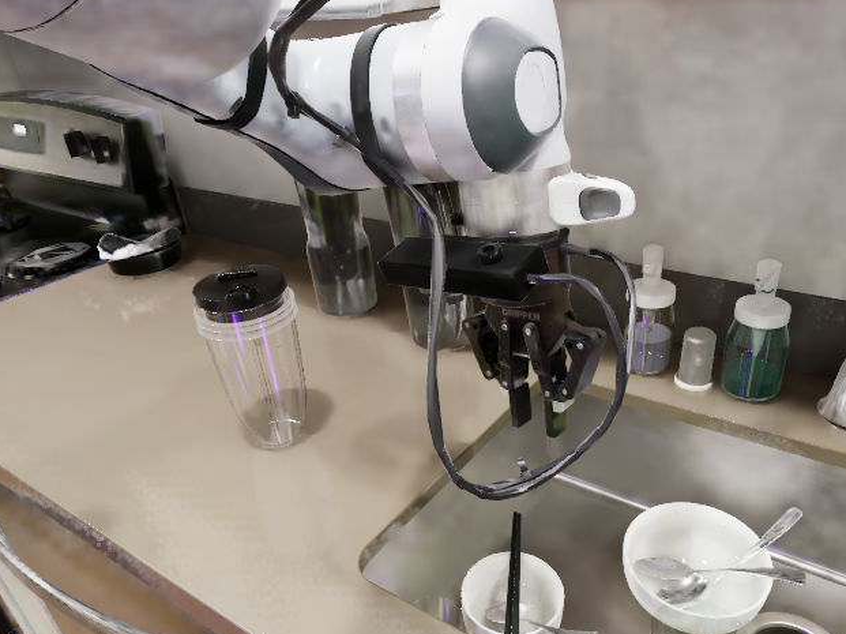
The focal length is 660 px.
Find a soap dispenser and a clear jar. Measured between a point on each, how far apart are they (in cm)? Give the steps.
Soap dispenser: at (760, 360), depth ≈ 75.9 cm
Clear jar: at (263, 391), depth ≈ 71.4 cm
Difference across the image ≈ 55.7 cm
Depth difference = 75.9 - 71.4 = 4.5 cm
Total distance = sqrt(difference across the image^2 + depth difference^2) = sqrt(55.7^2 + 4.5^2) = 55.9 cm
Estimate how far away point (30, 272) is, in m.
1.32
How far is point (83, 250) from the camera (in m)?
1.38
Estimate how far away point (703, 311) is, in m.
0.88
